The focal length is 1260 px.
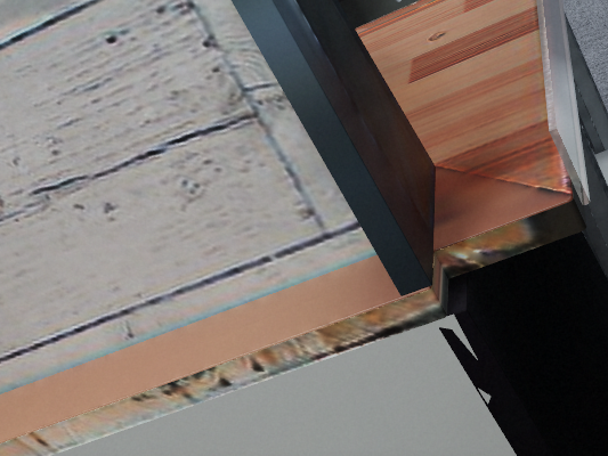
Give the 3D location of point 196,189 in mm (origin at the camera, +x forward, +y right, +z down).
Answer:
(432, -37, -13)

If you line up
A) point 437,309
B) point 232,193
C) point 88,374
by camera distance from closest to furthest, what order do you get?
1. point 437,309
2. point 232,193
3. point 88,374

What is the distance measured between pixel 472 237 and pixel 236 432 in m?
0.107

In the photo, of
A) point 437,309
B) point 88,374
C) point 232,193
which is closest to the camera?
point 437,309

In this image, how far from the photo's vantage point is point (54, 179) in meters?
0.438

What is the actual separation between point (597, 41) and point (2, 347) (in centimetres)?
163.9

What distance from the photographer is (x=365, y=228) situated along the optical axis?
39.2cm

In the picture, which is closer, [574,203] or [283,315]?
[574,203]

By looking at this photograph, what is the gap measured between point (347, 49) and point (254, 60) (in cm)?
3.8

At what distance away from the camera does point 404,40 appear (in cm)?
61.3

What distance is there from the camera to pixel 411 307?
404mm

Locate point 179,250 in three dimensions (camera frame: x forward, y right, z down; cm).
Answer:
(44.6, -4.4, 0.8)

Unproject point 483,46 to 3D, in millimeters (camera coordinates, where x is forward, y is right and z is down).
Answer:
(556, 79, -81)

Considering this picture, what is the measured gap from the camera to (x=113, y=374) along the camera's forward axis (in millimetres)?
456

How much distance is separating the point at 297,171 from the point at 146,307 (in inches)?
3.21

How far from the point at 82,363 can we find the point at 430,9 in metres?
0.269

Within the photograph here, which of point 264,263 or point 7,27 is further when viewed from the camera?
point 264,263

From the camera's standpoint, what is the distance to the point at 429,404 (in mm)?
423

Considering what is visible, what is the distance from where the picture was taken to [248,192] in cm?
43.0

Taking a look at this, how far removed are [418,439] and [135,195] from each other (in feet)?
0.423

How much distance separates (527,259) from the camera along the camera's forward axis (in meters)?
0.517

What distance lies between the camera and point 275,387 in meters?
0.427
